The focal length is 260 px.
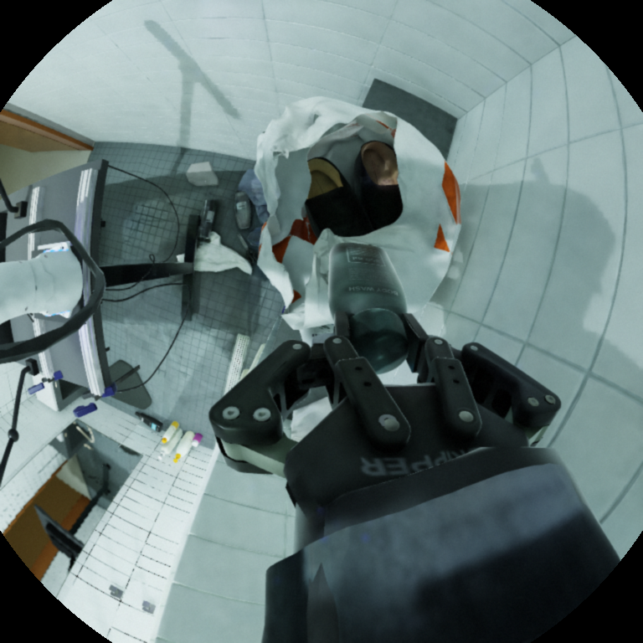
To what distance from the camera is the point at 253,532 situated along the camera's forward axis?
0.852 ft

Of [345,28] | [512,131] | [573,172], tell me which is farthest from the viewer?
[345,28]

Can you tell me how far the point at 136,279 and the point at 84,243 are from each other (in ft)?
1.20

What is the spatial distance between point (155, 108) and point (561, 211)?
1290 mm

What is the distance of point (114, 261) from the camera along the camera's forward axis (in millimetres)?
1283

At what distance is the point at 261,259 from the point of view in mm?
363

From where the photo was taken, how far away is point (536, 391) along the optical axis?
0.08 m

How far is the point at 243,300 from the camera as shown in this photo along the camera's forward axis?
4.602ft

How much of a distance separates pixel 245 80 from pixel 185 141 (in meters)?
0.83

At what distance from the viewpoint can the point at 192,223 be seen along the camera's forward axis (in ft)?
4.01

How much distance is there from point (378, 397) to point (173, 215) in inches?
62.54

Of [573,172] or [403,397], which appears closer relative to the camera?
[403,397]

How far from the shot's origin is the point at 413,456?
0.06 meters

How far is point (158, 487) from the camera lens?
111.6cm

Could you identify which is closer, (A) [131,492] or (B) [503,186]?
(B) [503,186]

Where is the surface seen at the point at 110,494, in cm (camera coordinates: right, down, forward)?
(-114.6, 94.1, 88.9)

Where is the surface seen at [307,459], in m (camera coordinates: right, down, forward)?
(-0.004, 0.037, 0.065)

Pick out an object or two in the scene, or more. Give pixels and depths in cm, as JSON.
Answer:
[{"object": "dark narrow container", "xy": [207, 228], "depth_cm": 125.6}, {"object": "white towel", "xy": [208, 254], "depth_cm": 131.9}, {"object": "grey bottle", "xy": [242, 202], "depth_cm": 124.4}]
